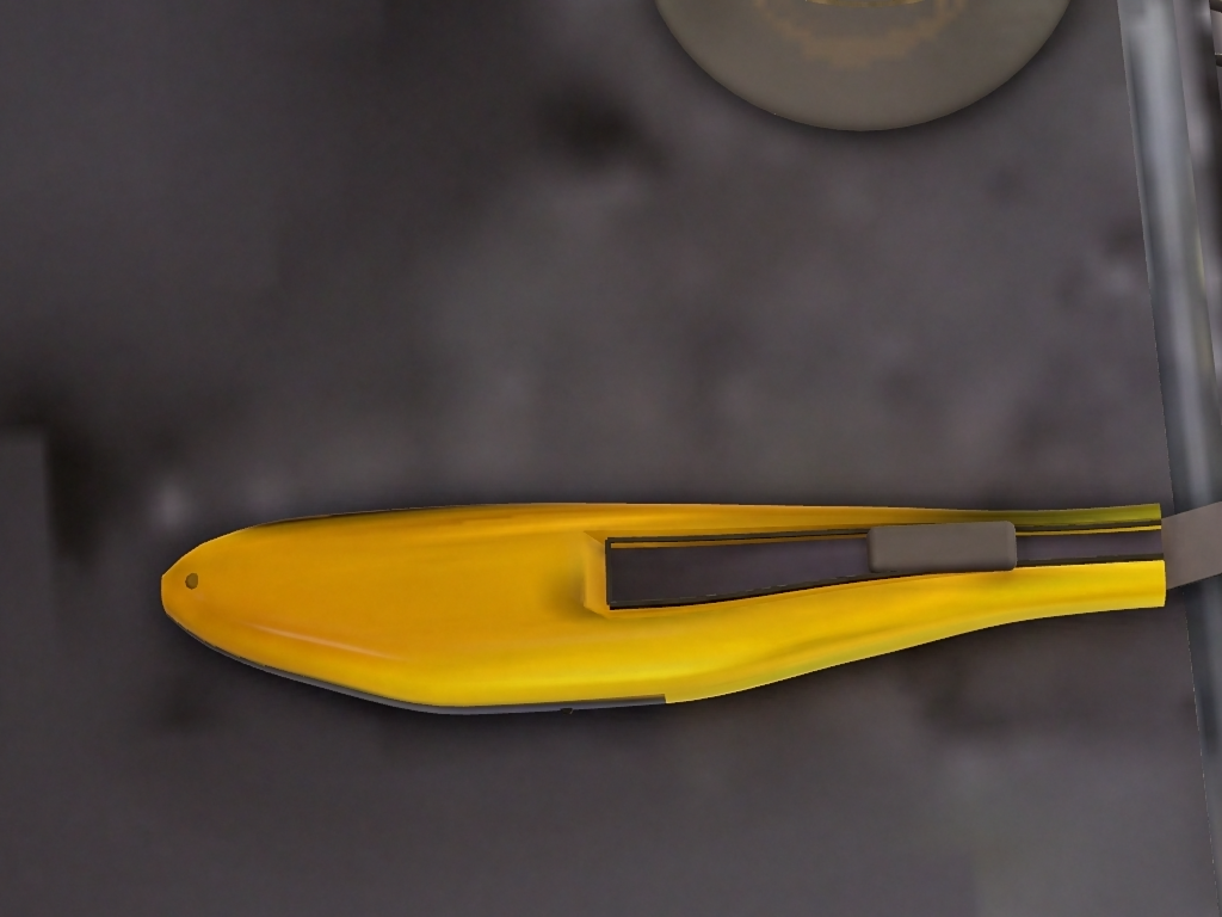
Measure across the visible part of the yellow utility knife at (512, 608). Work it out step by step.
True size ≈ 12.0 cm
Opposite edges: (164, 610), (1151, 606)
Size in pixels = √((1151 - 164)² + (610 - 606)²) = 987 px
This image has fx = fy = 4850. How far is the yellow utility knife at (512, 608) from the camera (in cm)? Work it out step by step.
Distance = focal length · true size / size in pixels = 4850 · 12.0 / 987 = 59.0 cm
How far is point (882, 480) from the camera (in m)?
0.603
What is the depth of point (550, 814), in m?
0.596
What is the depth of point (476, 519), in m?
0.589
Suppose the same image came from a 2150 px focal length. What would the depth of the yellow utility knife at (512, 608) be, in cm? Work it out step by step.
Distance = focal length · true size / size in pixels = 2150 · 12.0 / 987 = 26.1 cm
